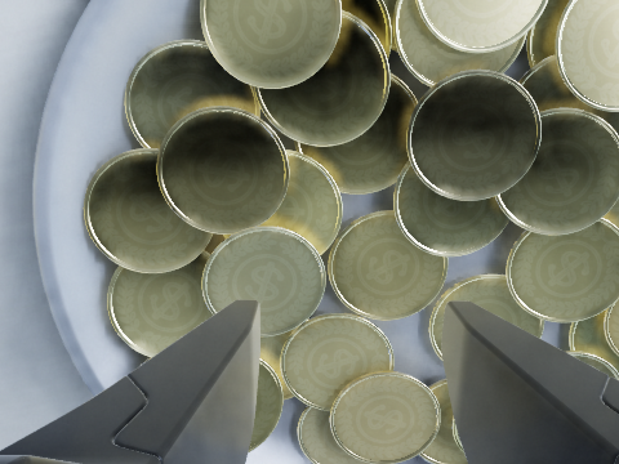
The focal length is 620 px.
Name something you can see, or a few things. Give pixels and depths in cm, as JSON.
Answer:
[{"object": "gold coin", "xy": [272, 280], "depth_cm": 17.0}]

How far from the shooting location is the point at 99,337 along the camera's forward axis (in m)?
0.173

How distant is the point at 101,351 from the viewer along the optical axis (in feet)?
0.569

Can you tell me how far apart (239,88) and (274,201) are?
1.18 inches

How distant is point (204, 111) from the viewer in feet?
0.506

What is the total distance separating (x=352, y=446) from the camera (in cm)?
19.1

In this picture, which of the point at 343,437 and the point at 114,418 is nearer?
the point at 114,418

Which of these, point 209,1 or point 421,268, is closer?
point 209,1

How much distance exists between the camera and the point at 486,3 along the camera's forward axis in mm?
145

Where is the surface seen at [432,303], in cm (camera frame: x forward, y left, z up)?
(18.0, -3.6, -2.1)

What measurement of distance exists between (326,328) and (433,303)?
0.032m

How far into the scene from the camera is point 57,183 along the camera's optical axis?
0.154 m

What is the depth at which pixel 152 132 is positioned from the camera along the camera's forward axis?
0.160 meters

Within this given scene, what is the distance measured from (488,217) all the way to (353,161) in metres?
0.040

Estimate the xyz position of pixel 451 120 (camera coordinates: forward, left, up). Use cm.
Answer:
(15.4, -3.6, 2.8)

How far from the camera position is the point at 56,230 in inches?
6.23

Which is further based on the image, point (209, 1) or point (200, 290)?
point (200, 290)
